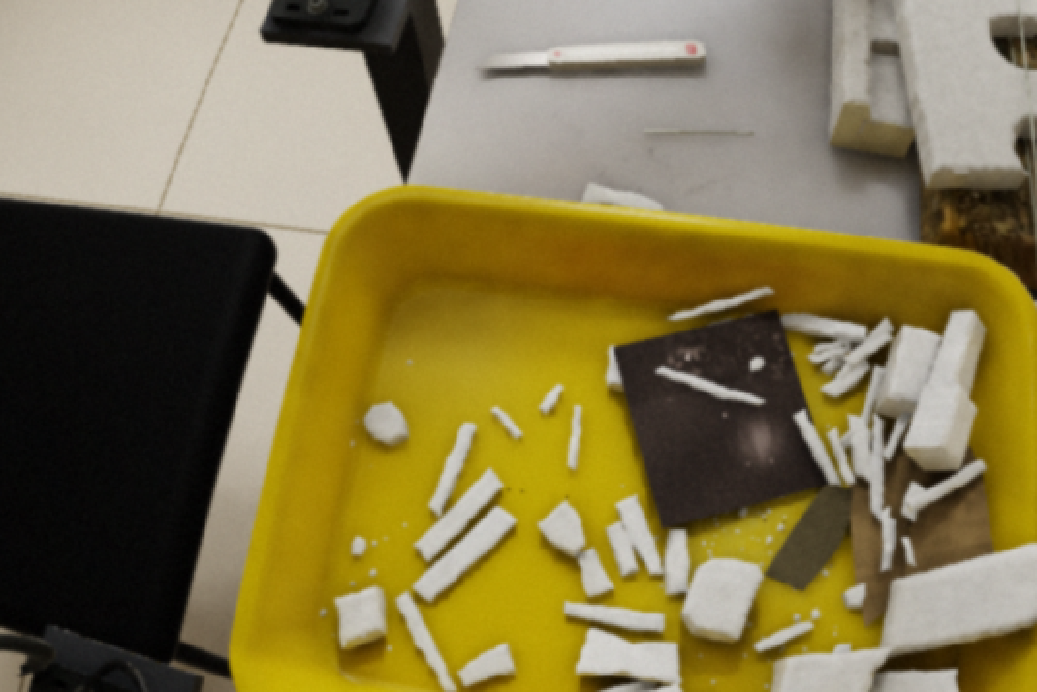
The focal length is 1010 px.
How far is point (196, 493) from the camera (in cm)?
88.5
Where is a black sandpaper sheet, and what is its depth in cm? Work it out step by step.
Pixel: (706, 464)
Endpoints: (697, 327), (745, 505)
Size in the image = √((745 - 697)² + (505 - 327)²) = 184 px
Physical size ≈ 10.1 cm
Depth = focal length · physical size / size in the image = 1010 · 10.1 / 184 = 55.4 cm
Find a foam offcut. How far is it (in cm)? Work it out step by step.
Pixel: (632, 661)
Endpoints: (581, 651), (677, 661)
Size in the image = √((677 - 581)² + (661 - 651)²) = 97 px
Physical size ≈ 4.8 cm
Depth = focal length · physical size / size in the image = 1010 · 4.8 / 97 = 50.0 cm
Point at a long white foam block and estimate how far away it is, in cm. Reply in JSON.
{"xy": [997, 603], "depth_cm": 44.4}
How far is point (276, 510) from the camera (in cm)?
47.7
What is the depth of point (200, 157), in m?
1.57
